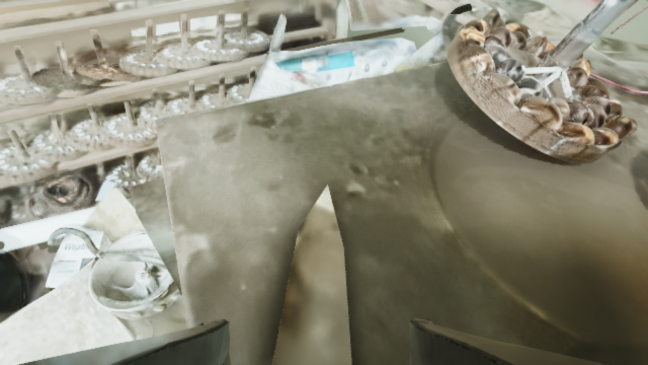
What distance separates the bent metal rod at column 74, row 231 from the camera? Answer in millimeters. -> Roughly 732 millimetres
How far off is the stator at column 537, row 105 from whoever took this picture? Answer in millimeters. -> Roughly 214 millimetres
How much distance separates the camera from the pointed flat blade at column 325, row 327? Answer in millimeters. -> Roughly 159 millimetres
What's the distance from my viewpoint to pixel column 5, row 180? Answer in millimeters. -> Roughly 792 millimetres
